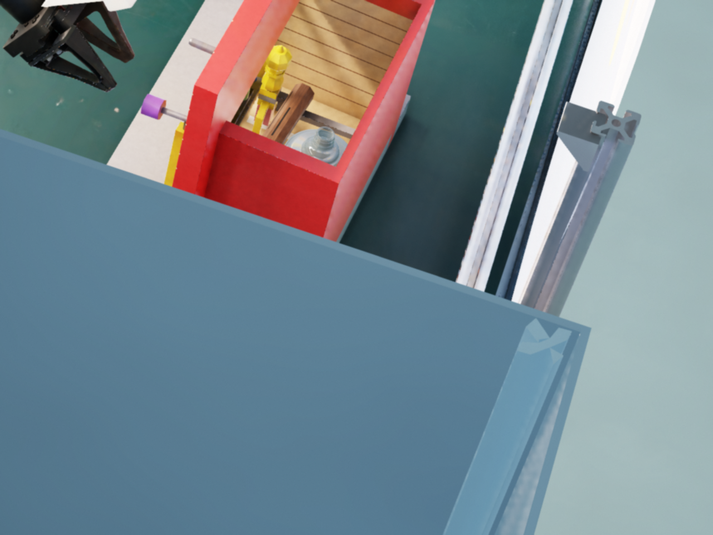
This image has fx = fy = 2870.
the log at <282, 126> depth (from camera) = 2.96 meters
distance camera to the peg at <156, 106> = 2.75 meters
estimated 3D distance, the peg at <156, 106> to the log at <282, 126> = 0.24 meters
distance from camera to the surface at <337, 235> = 2.96 meters
lens-to-baluster at <275, 83> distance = 2.98 meters
distance between the surface at <339, 132> and the baluster at <275, 83> = 0.09 meters
the surface at <337, 235>–the surface at <272, 54> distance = 0.20 meters
the surface at <272, 54> depth value = 2.95 meters
